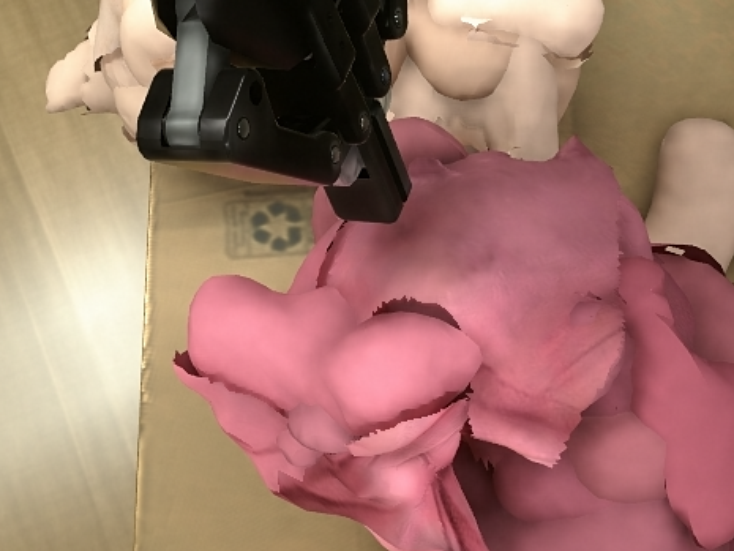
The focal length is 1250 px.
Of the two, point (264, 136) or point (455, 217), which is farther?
point (455, 217)

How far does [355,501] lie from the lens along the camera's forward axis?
39.9 centimetres

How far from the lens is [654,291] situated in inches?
15.00

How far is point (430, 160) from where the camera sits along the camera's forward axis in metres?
0.418

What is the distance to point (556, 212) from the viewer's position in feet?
1.318

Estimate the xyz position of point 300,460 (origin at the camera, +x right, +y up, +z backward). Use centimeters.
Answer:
(-2.1, -5.9, -39.5)

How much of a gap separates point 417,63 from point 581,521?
215 mm

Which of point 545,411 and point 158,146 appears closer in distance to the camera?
point 158,146

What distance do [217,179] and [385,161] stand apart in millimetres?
230

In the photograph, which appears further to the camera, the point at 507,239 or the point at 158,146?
the point at 507,239

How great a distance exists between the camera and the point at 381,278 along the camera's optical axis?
0.374 m

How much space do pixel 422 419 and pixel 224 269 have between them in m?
0.240

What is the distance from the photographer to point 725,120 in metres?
0.589

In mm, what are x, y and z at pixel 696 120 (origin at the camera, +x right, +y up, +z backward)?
(152, 71, -582)

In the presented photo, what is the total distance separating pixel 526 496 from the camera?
399mm

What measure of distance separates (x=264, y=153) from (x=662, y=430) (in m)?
0.156

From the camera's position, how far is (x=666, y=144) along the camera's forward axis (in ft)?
1.896

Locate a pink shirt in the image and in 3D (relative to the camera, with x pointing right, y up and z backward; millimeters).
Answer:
(526, 479), at (50, -65, -396)
